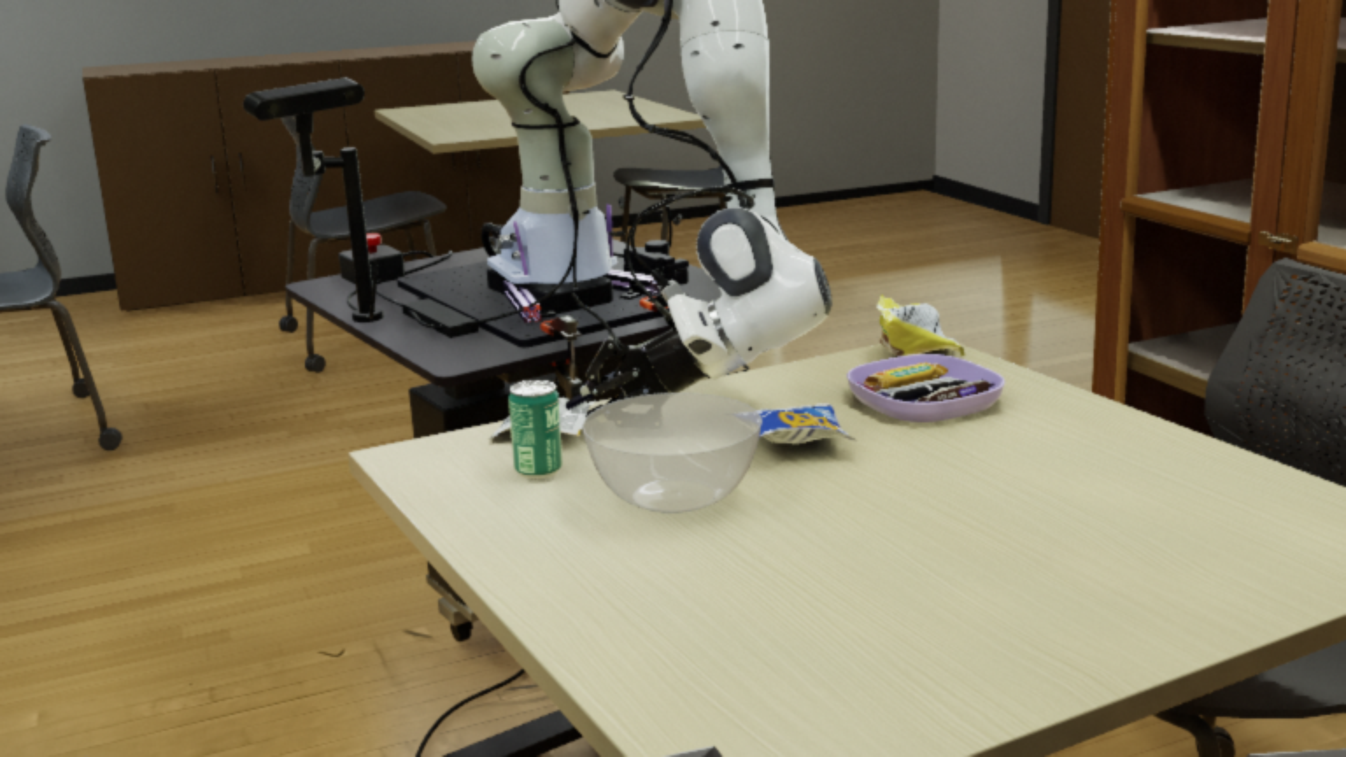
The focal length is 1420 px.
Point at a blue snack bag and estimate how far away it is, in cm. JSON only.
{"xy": [810, 419], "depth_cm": 168.9}
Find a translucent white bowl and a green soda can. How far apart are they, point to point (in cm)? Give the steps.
Translucent white bowl: pixel (640, 445), depth ≈ 165.4 cm
Green soda can: pixel (531, 409), depth ≈ 162.3 cm
Offset across the image ≈ 13.1 cm
Depth offset = 165.4 − 162.3 = 3.1 cm
Straight-line distance = √(offset across the image² + depth offset²) = √(13.1² + 3.1²) = 13.5 cm
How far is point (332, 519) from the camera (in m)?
3.372
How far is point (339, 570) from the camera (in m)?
3.103
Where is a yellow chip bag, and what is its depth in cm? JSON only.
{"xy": [898, 333], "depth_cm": 199.5}
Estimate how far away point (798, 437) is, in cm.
169.5
